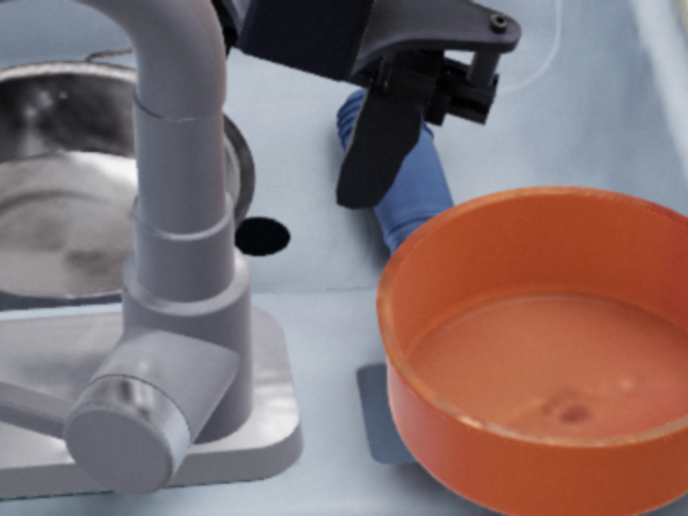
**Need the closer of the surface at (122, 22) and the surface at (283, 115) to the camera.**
surface at (122, 22)

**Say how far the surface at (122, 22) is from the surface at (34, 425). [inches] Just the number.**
4.0

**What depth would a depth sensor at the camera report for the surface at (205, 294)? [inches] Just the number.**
30.4

